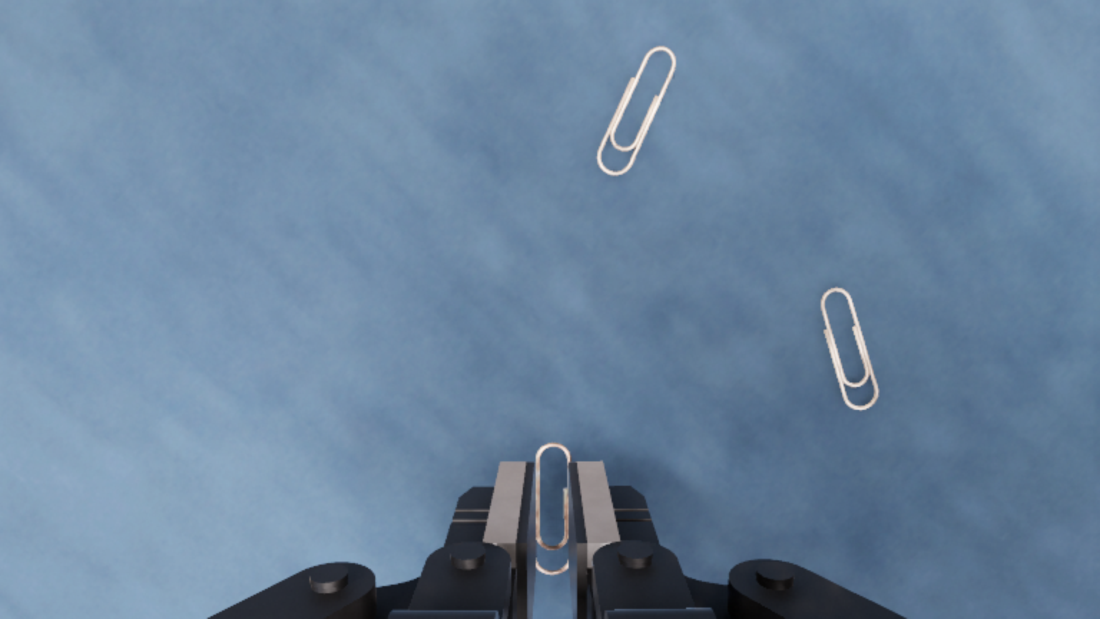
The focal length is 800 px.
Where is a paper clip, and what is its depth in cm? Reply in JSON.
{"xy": [632, 80], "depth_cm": 16.1}
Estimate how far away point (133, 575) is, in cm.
18.2
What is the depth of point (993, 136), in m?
0.165
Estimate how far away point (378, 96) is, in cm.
16.3
